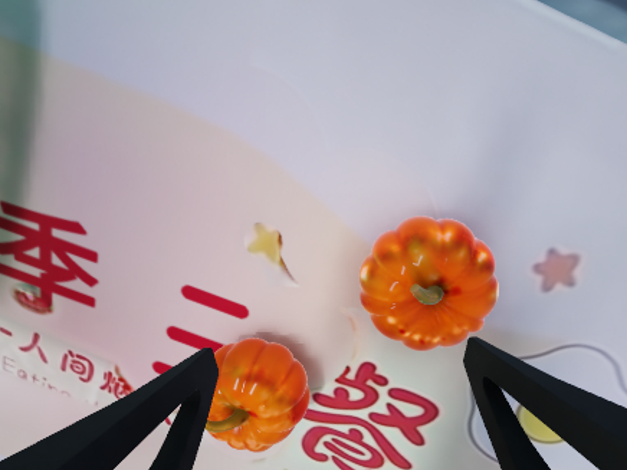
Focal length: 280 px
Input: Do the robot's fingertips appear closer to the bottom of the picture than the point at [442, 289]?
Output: yep
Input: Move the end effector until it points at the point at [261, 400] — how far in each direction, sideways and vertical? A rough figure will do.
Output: left by 5 cm; down by 9 cm
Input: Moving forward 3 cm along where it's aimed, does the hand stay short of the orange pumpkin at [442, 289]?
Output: yep
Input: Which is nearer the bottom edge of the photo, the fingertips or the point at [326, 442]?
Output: the point at [326, 442]
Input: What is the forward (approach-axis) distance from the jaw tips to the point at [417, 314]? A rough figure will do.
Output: 5 cm
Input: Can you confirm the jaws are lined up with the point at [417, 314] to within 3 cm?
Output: nope
